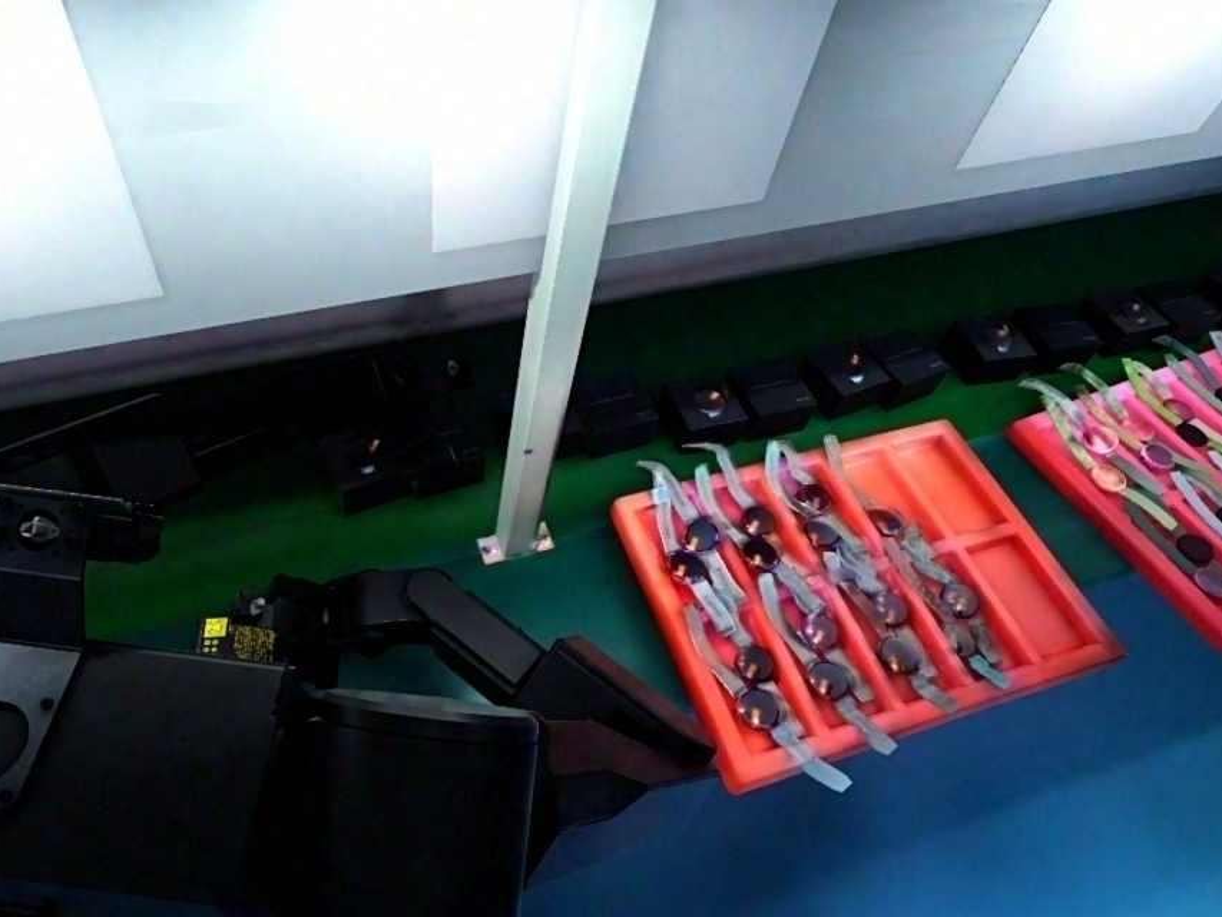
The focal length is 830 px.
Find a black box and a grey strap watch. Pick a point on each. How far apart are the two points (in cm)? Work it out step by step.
Black box: pixel (1185, 321), depth ≈ 132.7 cm
Grey strap watch: pixel (752, 555), depth ≈ 105.0 cm
Difference across the image ≈ 85.1 cm
Depth difference = 132.7 - 105.0 = 27.7 cm
Straight-line distance = sqrt(difference across the image^2 + depth difference^2) = sqrt(85.1^2 + 27.7^2) = 89.5 cm
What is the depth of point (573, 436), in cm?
112.5
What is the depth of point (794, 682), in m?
0.948
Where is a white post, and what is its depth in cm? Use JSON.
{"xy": [605, 42], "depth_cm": 53.2}
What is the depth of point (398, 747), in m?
0.386
